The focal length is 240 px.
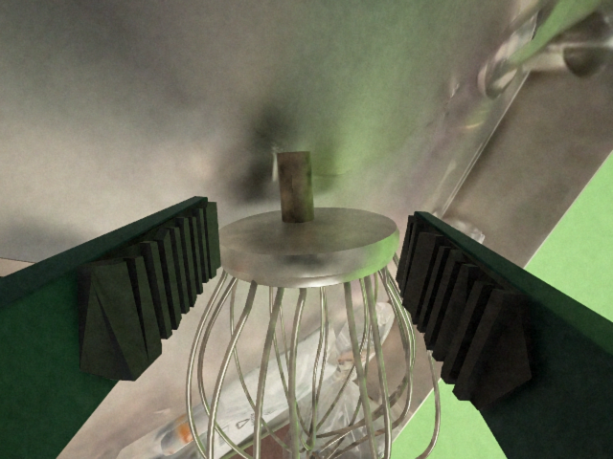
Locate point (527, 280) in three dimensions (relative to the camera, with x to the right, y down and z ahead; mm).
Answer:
(35, 8, 39)

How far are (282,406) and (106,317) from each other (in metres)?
0.45

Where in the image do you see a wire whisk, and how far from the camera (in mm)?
[337, 253], 115 mm

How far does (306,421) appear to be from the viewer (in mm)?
446

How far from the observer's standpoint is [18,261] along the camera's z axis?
119 mm

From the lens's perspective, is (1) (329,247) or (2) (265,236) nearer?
(1) (329,247)

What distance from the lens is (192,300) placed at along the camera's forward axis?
64mm

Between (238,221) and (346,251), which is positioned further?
(238,221)

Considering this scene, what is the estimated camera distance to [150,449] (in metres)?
0.27

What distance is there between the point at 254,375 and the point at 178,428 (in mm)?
91

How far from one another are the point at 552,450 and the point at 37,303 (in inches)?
2.61

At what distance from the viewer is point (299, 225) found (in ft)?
0.53

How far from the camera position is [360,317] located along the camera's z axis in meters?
0.42

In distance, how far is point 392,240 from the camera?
0.14 meters

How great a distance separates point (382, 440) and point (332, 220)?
1.591 feet

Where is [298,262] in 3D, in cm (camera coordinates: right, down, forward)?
(-0.4, 1.5, 11.3)

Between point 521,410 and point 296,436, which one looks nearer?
point 521,410

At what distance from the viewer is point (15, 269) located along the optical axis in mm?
120
